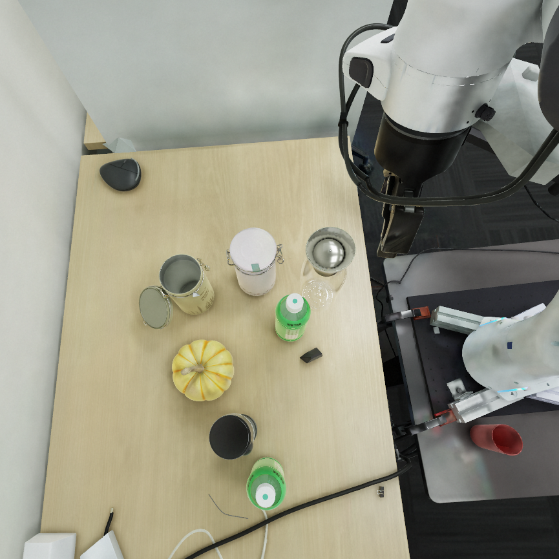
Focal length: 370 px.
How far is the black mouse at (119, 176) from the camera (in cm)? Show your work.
Real size ≈ 9.9 cm
Endpoints: (103, 180), (140, 171)
Size in the image = √((140 - 103)² + (180 - 171)²) = 38 px
Distance from the camera = focal length · real size / size in the image = 370 · 9.9 / 38 = 96.4 cm
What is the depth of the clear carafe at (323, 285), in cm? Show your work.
Real size ≈ 8.1 cm
Endpoints: (300, 279), (341, 290)
Size in the image = √((341 - 300)² + (290 - 279)²) = 42 px
Distance from the camera = focal length · real size / size in the image = 370 · 8.1 / 42 = 71.4 cm
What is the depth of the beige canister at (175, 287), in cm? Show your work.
Real size ≈ 15.9 cm
Endpoints: (138, 303), (206, 276)
Size in the image = √((206 - 138)² + (303 - 276)²) = 73 px
Distance from the camera = focal length · real size / size in the image = 370 · 15.9 / 73 = 80.6 cm
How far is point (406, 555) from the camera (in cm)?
70.1
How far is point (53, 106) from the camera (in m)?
0.958
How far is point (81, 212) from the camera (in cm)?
96.0
